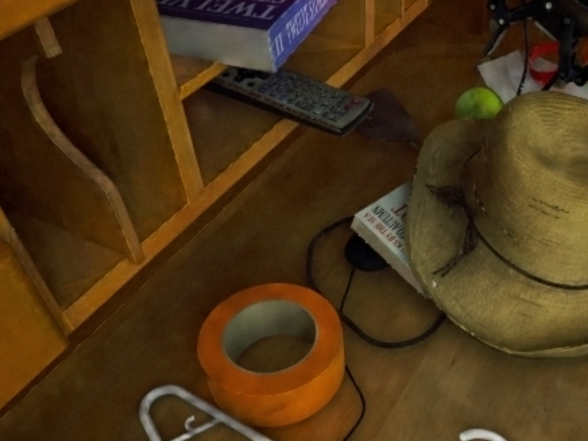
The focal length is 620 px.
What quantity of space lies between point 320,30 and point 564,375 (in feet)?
1.362

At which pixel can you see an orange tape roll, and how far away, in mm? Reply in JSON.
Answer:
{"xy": [251, 316], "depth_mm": 550}

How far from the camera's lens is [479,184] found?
562 mm

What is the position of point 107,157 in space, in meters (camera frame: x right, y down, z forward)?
(-0.139, -0.046, 0.502)

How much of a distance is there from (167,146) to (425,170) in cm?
29.6

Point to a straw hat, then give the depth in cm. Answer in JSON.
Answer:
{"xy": [559, 194], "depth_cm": 48.0}

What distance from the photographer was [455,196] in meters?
0.594

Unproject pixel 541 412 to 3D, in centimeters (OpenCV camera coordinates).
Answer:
(20.6, 15.9, 48.2)

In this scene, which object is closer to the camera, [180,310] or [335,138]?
[180,310]

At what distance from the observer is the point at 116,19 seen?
39.7 centimetres

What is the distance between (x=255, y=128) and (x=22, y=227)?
0.633 feet

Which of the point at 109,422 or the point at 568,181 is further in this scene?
the point at 109,422

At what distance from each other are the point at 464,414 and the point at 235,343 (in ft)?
0.682

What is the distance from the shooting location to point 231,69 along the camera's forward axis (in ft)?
1.907

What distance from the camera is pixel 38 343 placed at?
1.208 ft

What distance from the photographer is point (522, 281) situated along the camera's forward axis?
0.527 m

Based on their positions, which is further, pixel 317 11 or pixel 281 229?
pixel 281 229

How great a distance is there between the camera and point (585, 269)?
0.508 m

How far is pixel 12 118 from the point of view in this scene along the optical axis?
0.399m
